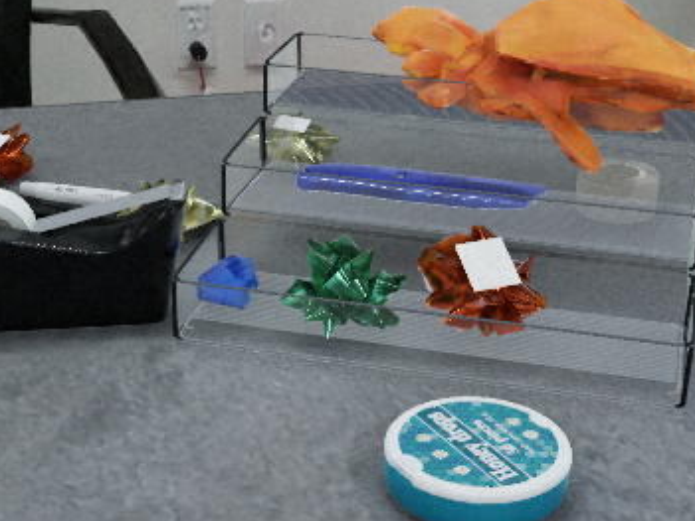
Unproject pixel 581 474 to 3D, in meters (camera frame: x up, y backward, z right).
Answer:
(-0.092, -0.568, 0.100)

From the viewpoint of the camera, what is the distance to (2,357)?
2.143ft

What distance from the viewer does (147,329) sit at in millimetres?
682

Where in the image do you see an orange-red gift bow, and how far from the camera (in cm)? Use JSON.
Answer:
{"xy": [474, 290], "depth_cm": 64.6}

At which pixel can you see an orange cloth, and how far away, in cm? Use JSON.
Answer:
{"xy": [557, 30], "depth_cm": 74.4}

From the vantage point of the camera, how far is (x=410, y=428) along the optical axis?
22.05 inches

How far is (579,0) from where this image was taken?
773 mm

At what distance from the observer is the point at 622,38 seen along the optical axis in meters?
0.727

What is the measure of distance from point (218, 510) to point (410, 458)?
0.265ft

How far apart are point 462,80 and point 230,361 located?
22.2cm

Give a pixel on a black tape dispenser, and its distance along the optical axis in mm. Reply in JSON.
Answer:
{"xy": [70, 282], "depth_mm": 667}

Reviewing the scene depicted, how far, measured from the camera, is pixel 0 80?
1640 millimetres

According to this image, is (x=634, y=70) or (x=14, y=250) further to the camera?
(x=634, y=70)

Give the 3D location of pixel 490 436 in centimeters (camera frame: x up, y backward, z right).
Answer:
(-7.4, -55.5, 6.0)

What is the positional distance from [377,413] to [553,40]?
24.8 cm

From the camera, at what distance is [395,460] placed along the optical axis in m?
0.538

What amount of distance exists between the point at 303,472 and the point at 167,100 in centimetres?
52.1

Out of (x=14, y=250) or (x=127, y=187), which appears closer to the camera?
(x=14, y=250)

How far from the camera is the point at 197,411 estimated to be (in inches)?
24.01
